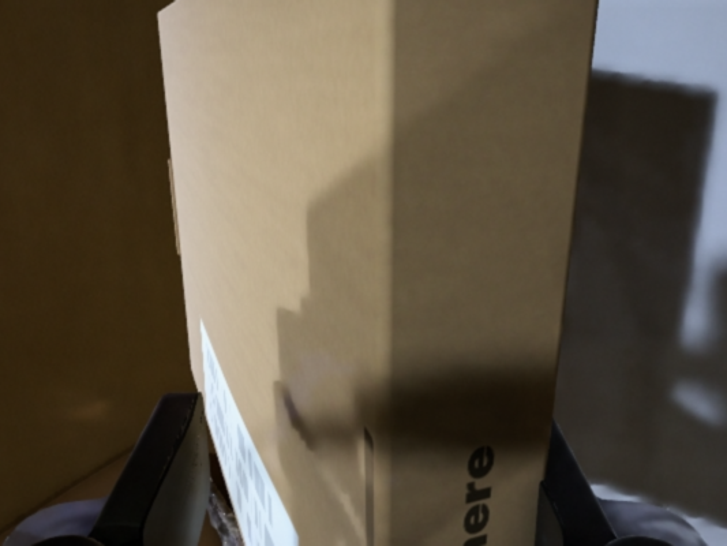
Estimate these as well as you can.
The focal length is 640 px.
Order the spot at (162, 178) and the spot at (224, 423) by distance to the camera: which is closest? The spot at (224, 423) is closest.
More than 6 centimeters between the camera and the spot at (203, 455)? Yes
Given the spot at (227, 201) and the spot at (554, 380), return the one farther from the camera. The spot at (227, 201), I'd say.
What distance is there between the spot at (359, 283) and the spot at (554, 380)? I get 2.9 centimeters.
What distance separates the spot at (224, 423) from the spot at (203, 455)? Approximately 10.5 centimeters.
